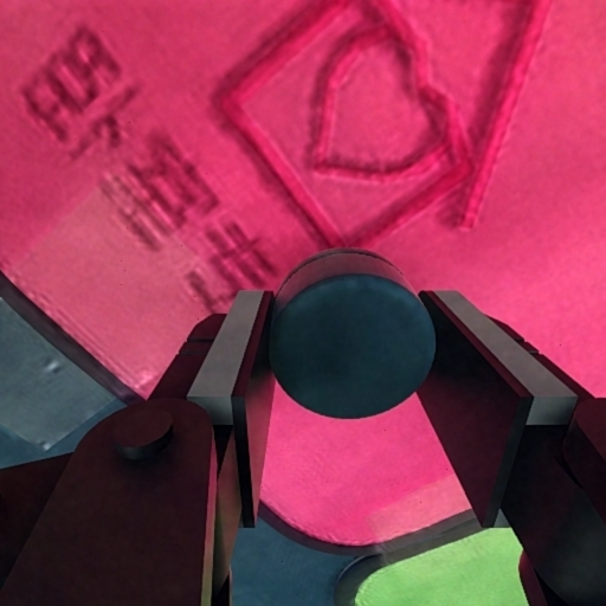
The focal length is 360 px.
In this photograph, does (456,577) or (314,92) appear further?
(456,577)

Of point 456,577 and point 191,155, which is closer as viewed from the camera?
point 191,155

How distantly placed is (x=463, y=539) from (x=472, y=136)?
15.7cm

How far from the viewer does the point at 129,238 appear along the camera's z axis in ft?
0.327

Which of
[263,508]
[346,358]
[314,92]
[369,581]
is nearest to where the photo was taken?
[346,358]

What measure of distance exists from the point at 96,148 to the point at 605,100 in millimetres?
126

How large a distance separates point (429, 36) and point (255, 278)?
0.237 feet

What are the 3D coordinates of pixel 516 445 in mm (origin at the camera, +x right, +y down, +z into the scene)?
(26, 17, 43)

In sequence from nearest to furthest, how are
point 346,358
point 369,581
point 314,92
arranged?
point 346,358
point 314,92
point 369,581

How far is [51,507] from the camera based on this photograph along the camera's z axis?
27 mm

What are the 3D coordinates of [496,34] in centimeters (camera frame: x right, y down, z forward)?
(4.4, -6.1, 8.1)

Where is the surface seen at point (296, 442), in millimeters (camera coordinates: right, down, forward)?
(-2, 50, 128)

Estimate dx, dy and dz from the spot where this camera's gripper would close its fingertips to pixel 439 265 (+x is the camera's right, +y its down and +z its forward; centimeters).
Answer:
(3.0, -1.9, 3.0)

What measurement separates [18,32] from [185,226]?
55 millimetres

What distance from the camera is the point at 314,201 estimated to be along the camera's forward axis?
0.313 ft

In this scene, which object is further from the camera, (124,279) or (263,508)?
(263,508)

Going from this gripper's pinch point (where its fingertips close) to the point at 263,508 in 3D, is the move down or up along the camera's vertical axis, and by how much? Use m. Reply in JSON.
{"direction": "down", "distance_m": 0.073}

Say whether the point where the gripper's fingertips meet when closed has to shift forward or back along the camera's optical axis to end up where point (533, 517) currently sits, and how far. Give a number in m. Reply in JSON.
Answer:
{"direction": "back", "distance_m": 0.032}

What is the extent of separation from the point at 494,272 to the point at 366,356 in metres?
0.061

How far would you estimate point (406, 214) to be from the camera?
0.316 ft

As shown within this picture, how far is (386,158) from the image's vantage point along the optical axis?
0.091 meters

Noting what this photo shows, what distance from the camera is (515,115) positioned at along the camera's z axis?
3.42 inches

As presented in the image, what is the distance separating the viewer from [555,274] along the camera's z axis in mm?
103

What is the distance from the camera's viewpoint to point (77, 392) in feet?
0.413

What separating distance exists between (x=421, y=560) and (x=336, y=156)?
0.559 ft

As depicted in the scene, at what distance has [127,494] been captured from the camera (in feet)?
0.090

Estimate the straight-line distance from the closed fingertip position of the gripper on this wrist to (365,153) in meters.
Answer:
0.051
